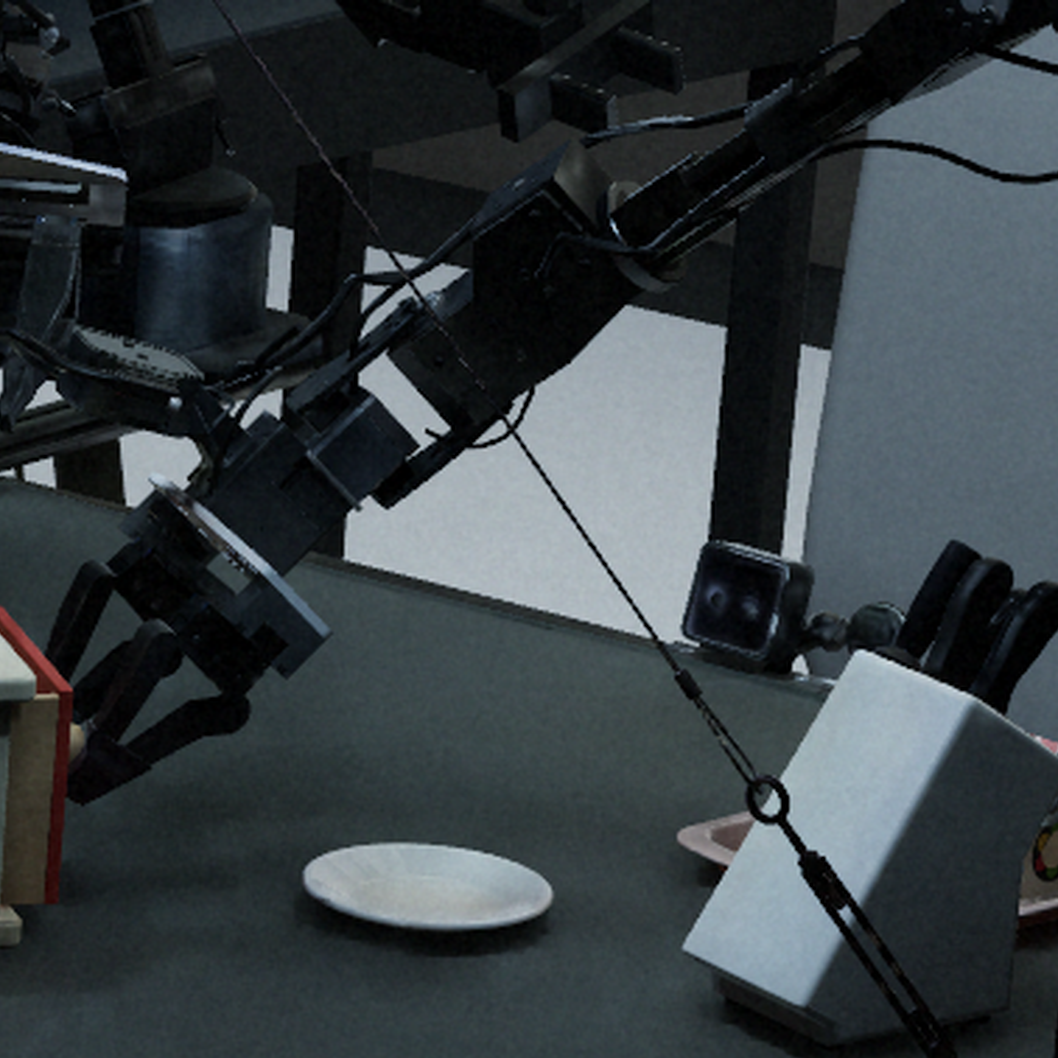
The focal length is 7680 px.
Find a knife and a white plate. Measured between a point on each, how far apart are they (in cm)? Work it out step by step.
Knife: pixel (961, 617), depth ≈ 295.1 cm
White plate: pixel (522, 894), depth ≈ 306.3 cm
Gap in the image plane ≈ 19.7 cm
Depth gap = 306.3 - 295.1 = 11.2 cm
Total distance = √(gap in the image plane² + depth gap²) = √(19.7² + 11.2²) = 22.7 cm
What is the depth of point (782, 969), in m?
2.921
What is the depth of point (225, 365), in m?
3.756
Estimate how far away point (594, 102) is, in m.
3.601
